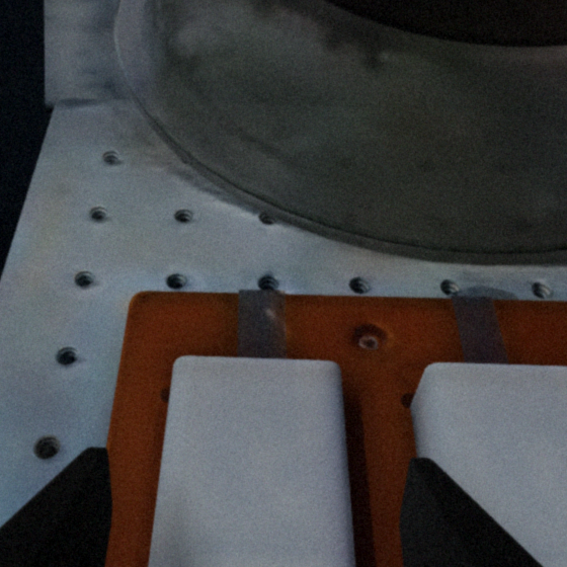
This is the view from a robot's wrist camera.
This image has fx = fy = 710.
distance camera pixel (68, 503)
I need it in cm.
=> 8.6cm
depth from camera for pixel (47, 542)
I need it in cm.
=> 7.7cm
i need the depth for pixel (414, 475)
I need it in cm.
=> 10.4cm
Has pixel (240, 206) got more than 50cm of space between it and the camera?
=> no
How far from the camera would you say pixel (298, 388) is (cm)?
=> 13.6cm
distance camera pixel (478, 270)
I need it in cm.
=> 20.1cm
